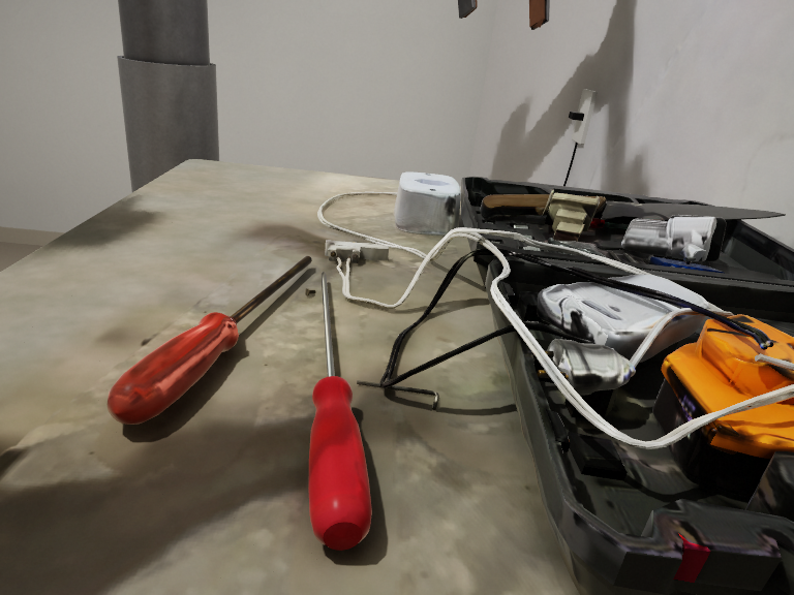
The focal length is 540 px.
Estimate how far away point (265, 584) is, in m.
0.200
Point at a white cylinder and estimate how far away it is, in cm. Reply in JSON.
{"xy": [680, 238], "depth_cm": 49.7}
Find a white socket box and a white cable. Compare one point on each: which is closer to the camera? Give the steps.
White socket box: pixel (423, 196), depth ≈ 55.5 cm
White cable: pixel (537, 347), depth ≈ 28.0 cm
Comparison: 28.0 < 55.5
Closer: white cable
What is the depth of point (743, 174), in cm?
74.2
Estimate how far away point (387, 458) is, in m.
0.266
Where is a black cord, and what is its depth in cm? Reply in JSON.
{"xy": [755, 335], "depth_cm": 27.4}
